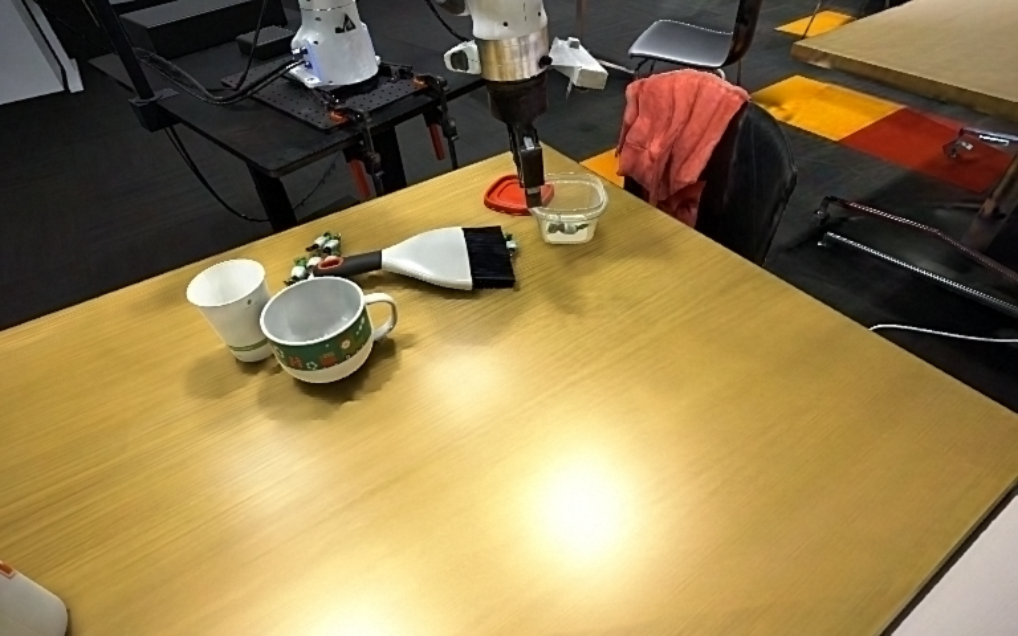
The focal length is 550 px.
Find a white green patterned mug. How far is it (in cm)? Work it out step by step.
Location: (320, 350)
Endpoints: (282, 366), (360, 288)
Span in the image = sqrt((360 - 282)**2 + (366 - 288)**2) = 110 px
Physical span ~ 12.6 cm
Distance = focal length * physical span / span in the image = 550 * 12.6 / 110 = 63.0 cm
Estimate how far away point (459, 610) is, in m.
0.472
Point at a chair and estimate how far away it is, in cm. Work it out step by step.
Location: (692, 41)
Endpoints: (637, 39), (751, 43)
Span in the image = sqrt((751 - 637)**2 + (43 - 39)**2) = 114 px
Physical span ~ 47.2 cm
Distance = focal length * physical span / span in the image = 550 * 47.2 / 114 = 227.7 cm
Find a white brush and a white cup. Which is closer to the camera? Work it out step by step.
White brush: pixel (488, 259), depth ~ 80.4 cm
White cup: pixel (235, 297), depth ~ 71.1 cm
Comparison: 71.1 < 80.4
Closer: white cup
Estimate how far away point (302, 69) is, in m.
1.215
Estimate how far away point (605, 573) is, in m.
0.488
